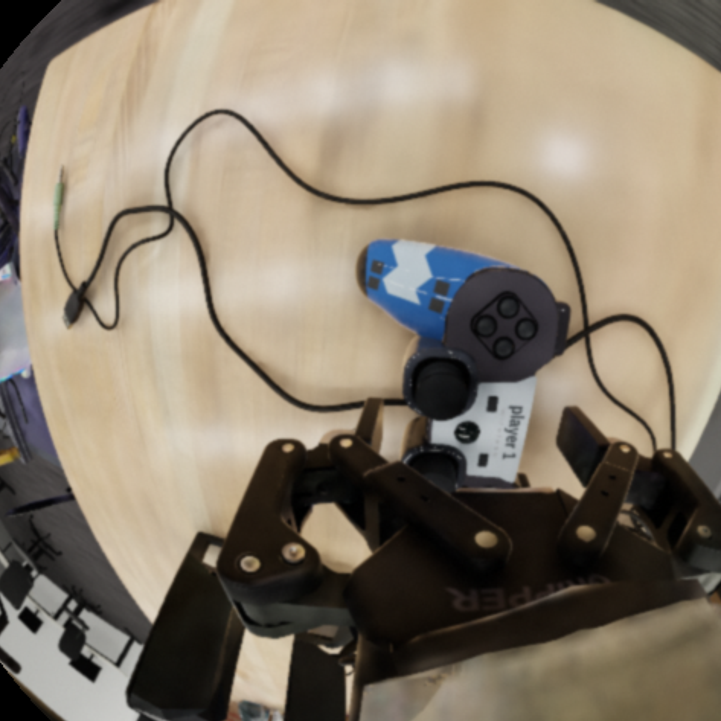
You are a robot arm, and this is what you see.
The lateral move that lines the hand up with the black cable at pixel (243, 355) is 12.3 centimetres to the left.
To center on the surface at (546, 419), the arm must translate right.
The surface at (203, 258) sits 16.2 centimetres from the gripper's fingertips.
